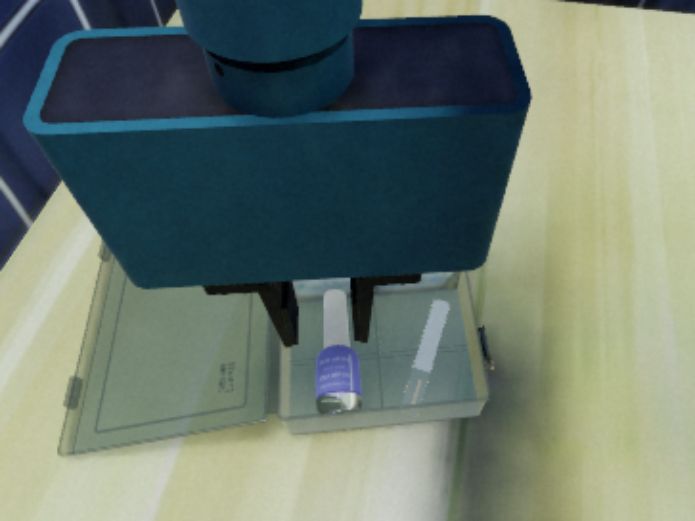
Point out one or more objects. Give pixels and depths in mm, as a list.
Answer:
- purple nail polish bottle [339, 359]: 366 mm

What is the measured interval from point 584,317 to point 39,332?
390 mm

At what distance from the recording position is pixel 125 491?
1.182 feet

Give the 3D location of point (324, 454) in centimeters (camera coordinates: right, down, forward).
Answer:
(-1.4, 12.1, 36.5)

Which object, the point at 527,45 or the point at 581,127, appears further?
the point at 527,45

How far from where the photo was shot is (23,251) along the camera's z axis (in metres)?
0.46

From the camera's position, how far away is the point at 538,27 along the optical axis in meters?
0.59

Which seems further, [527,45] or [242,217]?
[527,45]

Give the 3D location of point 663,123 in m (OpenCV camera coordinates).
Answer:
(0.291, -0.126, 0.507)

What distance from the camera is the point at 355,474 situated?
35.7cm

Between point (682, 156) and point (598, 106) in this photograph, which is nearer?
point (682, 156)

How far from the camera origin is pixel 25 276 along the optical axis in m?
0.45

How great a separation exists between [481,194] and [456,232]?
0.85 inches

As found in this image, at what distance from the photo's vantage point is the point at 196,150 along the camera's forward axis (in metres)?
0.17

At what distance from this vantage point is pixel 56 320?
1.402 feet

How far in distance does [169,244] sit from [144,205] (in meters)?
0.02

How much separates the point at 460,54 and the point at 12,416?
14.61 inches

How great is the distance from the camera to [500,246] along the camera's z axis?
0.44 metres
